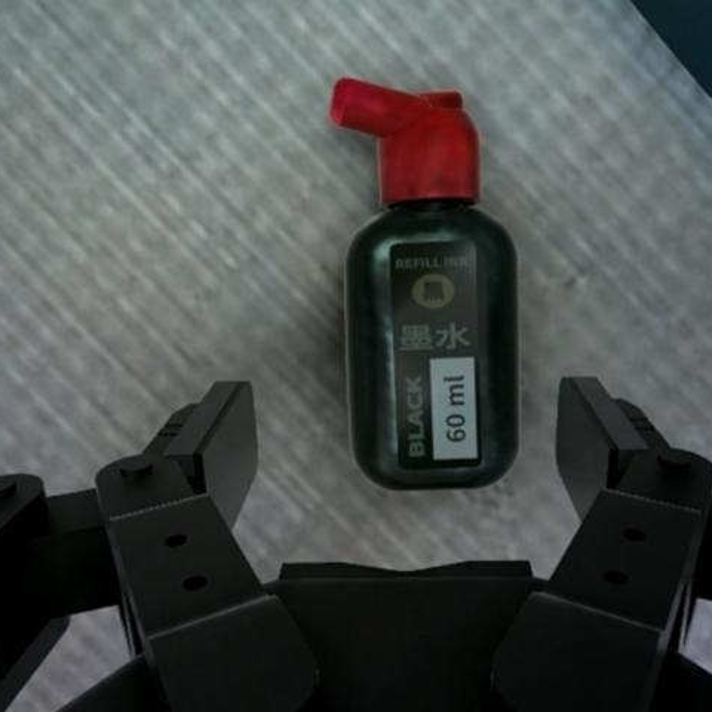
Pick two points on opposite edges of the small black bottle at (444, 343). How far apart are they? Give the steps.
True size ~ 4.8 cm
Edges: (345, 346), (520, 342)
Size in the image = sqrt((520 - 345)**2 + (346 - 342)**2) = 175 px
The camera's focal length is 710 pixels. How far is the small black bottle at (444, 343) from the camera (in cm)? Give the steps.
Distance = focal length * true size / size in the image = 710 * 4.8 / 175 = 19.5 cm
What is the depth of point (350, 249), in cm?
19.1
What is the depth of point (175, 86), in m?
0.210
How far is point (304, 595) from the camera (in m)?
0.081
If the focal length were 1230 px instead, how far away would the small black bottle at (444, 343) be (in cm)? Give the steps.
Distance = focal length * true size / size in the image = 1230 * 4.8 / 175 = 33.7 cm
